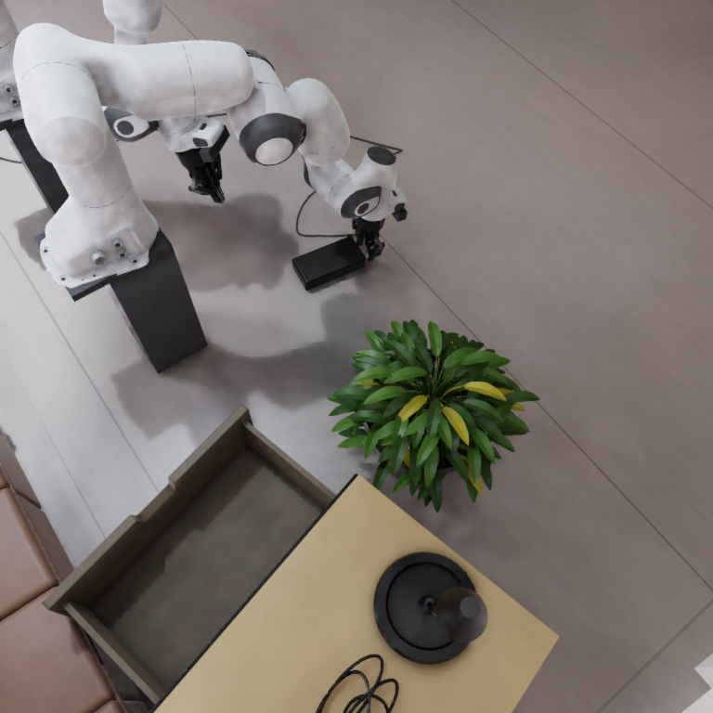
What's the z-distance of the lamp at pixel column 434, row 627 from the camera?
[a] 0.6 m
[b] 1.7 m
[c] 0.4 m
[d] 1.0 m
[d] 1.0 m

Tell me the distance between the lamp at pixel column 434, row 627 and the power brick at pixel column 331, row 257.
[a] 0.7 m
[b] 1.0 m
[b] 1.0 m

Distance of the point at column 565, row 47 from the lens?
[a] 1.4 m
[b] 2.2 m
[c] 0.9 m
[d] 0.6 m
[b] 2.2 m

Compare the depth of the power brick at pixel column 331, row 257 and the point at column 357, row 408; which is closer to the camera?
[a] the power brick at pixel column 331, row 257
[b] the point at column 357, row 408
[b] the point at column 357, row 408

Could you work out the distance between the point at column 309, row 28 and the point at column 534, row 143?
[a] 1.9 m
[b] 4.2 m
[c] 0.9 m
[c] 0.9 m

